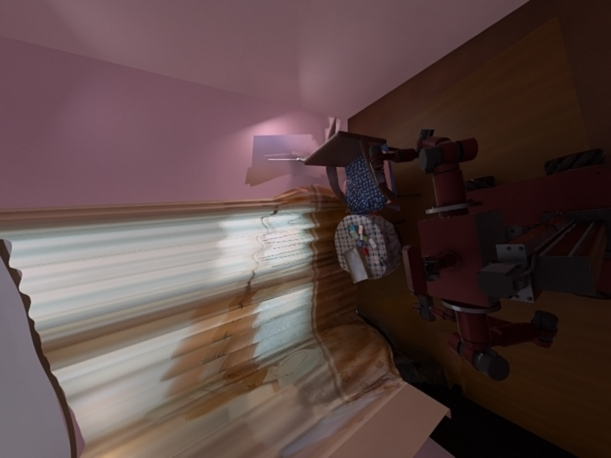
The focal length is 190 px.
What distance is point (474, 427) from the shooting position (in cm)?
124.6

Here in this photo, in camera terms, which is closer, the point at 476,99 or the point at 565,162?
the point at 565,162

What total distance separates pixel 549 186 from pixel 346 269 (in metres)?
1.364

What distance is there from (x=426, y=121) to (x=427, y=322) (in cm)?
183.7

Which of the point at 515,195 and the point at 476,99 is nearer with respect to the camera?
the point at 515,195

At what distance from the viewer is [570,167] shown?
0.947m

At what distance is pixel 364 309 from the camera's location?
2.480 meters

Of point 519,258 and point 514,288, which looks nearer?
point 514,288

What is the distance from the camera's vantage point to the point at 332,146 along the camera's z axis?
4.656ft

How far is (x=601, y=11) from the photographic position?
89.9 centimetres

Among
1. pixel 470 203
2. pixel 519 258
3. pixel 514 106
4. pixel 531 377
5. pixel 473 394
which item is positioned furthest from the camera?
pixel 473 394

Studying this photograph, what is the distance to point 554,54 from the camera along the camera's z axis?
1.025 m

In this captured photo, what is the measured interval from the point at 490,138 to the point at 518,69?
1.255ft

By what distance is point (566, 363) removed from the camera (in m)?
1.115

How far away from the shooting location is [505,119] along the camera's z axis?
1.206 metres

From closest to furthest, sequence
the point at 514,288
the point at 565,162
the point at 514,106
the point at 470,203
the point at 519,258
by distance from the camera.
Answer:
1. the point at 514,288
2. the point at 519,258
3. the point at 470,203
4. the point at 565,162
5. the point at 514,106

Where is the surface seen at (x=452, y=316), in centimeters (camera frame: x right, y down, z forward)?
(80.2, 48.0, 101.9)

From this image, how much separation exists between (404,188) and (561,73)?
1.017 m

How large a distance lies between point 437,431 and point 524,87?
2.347 metres

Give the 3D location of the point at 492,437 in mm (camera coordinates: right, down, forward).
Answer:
(1175, 1315, 1175)

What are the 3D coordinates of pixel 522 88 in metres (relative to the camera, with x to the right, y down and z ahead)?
(1.317, -0.853, 1.133)

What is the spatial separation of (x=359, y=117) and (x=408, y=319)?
90.72 inches

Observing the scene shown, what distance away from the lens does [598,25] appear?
2.986ft
